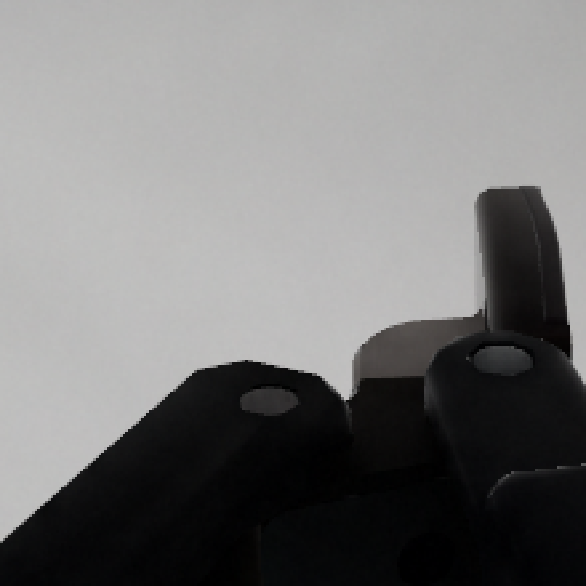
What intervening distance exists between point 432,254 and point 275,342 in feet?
0.124

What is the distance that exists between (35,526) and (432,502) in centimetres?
3.1

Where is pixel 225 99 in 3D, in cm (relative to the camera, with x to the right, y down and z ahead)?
(-1.3, -3.7, 29.9)

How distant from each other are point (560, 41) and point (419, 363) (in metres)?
0.172

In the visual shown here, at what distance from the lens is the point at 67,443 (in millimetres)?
334

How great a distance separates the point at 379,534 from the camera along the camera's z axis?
4.62 inches

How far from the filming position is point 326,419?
0.115 metres

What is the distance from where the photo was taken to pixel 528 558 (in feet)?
0.306

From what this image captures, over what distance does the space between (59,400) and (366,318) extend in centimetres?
6.7

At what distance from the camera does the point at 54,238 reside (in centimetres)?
31.3

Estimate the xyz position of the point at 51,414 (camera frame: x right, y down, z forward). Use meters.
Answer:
(-0.050, 0.025, 0.331)

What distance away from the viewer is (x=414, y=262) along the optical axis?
0.313 metres

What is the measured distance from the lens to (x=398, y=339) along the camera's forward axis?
0.449ft

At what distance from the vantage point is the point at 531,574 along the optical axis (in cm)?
9.2

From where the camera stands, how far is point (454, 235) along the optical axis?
0.310 meters

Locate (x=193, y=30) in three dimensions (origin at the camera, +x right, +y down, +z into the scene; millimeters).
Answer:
(-19, -49, 293)

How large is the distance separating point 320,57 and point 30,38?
2.16 inches
